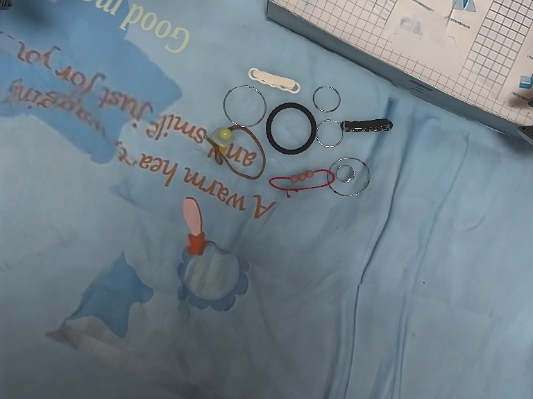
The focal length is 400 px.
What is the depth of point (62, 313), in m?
0.357
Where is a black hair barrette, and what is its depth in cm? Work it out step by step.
Position in the image: (355, 125)
Edge pixels: (340, 127), (392, 124)
Span in the image = √((392 − 340)² + (127 − 124)²) = 52 px
True span ≈ 5.7 cm
Distance = focal length × true span ÷ span in the image = 400 × 5.7 ÷ 52 = 43.8 cm
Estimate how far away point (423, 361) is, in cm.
38.7
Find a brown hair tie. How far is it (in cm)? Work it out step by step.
Position in the image: (222, 140)
Edge pixels: (225, 128), (252, 180)
Span in the image = √((252 − 225)² + (180 − 128)²) = 59 px
True span ≈ 6.0 cm
Distance = focal length × true span ÷ span in the image = 400 × 6.0 ÷ 59 = 40.7 cm
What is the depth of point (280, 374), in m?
0.363
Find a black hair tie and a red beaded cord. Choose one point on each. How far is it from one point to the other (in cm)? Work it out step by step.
Black hair tie: at (284, 152), depth ≈ 42.5 cm
Red beaded cord: at (295, 177), depth ≈ 42.0 cm
Gap across the image ≈ 3.0 cm
Depth gap = 42.5 − 42.0 = 0.5 cm
Distance = √(gap across the image² + depth gap²) = √(3.0² + 0.5²) = 3.0 cm
